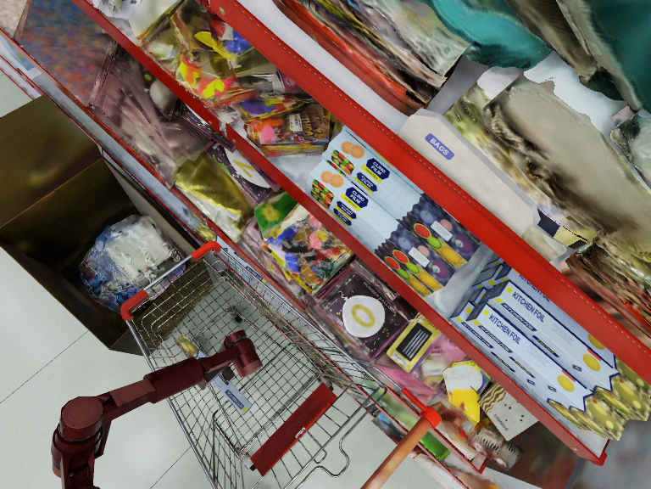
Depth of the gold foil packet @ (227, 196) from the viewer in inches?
42.5 in
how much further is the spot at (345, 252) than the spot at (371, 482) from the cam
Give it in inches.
8.9 in
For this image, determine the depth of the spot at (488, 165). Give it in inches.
18.4 in
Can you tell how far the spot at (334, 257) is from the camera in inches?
40.3 in
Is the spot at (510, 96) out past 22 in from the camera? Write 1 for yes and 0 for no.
0
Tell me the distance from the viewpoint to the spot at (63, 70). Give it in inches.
42.7 in
